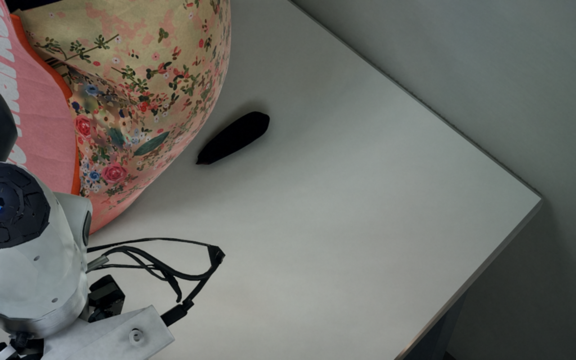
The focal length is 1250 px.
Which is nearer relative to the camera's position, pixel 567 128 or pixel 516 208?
pixel 567 128

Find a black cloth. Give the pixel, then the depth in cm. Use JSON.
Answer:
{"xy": [254, 127], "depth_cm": 166.4}

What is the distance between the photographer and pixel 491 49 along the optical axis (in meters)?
1.508

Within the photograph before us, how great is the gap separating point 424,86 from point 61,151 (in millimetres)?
502

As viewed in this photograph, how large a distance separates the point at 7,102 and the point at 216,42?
10.12 inches

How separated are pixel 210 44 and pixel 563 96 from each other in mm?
418

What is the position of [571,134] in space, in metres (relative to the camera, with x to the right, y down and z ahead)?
(0.343, -0.055, 1.512)

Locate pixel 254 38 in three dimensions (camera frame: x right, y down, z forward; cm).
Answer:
(-4.8, -20.0, 176.2)

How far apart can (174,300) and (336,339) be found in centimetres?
21.2

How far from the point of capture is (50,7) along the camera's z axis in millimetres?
1307

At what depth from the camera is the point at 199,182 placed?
1663 mm

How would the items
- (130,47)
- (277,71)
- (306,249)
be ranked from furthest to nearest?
(277,71) > (306,249) > (130,47)

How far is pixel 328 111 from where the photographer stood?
1711 mm

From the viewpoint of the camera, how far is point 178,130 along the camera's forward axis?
1.491 meters

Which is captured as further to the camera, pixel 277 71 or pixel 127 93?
pixel 277 71

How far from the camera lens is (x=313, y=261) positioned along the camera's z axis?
1614 millimetres

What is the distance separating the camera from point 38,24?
4.296 feet

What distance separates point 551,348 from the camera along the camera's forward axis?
78.95 inches
